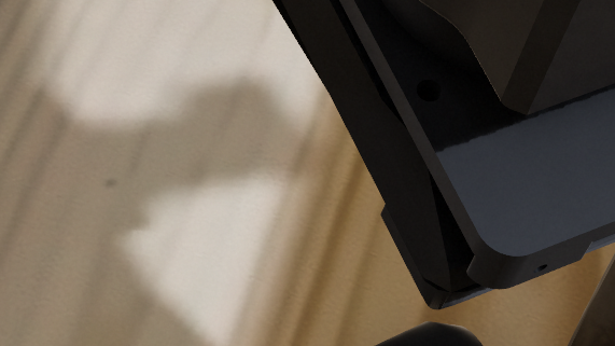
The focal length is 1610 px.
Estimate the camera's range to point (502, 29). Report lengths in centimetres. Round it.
22 centimetres

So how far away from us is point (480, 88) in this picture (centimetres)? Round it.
25 centimetres

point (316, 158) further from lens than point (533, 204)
yes

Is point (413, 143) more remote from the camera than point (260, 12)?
no

